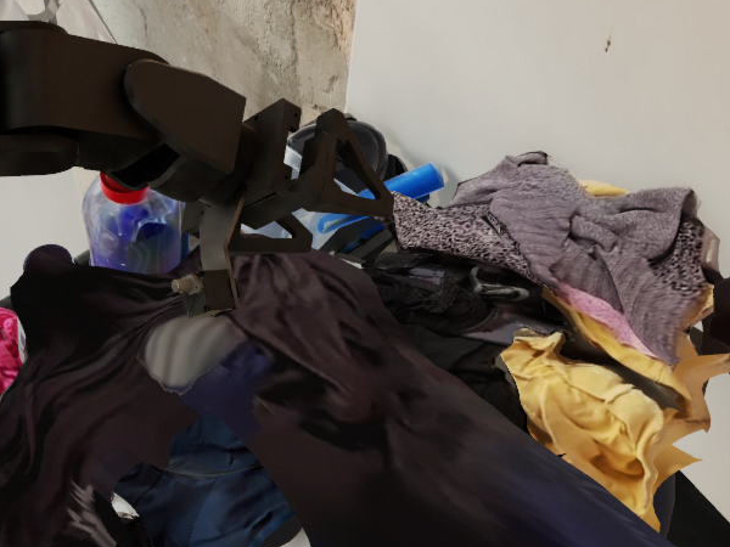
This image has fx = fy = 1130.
[request] Report the depth value at the yellow garment near (596,404).
[reply] 0.830 metres
[request] Give me the range from the camera to the purple grey garment near (650,302).
[reply] 0.825 metres
[request] How far into the scene is the dark garment near (347,357), counting from the camera?
[reply] 0.800 metres
[request] I'd like to know which is nearer the camera: the surface at (156,117) or the surface at (447,484).
[reply] The surface at (156,117)
[request] How far apart are the yellow garment near (596,404) and the surface at (544,492) in real space, point to point?
[reply] 0.087 metres
[request] Now determine: the surface at (426,281) or the surface at (364,475), which is farther from the camera?
[reply] The surface at (426,281)
[request] is the surface at (342,165) more distant from the lens than the surface at (544,492)
[reply] Yes
[request] distance from camera to the surface at (229,411)?
[reply] 0.791 metres
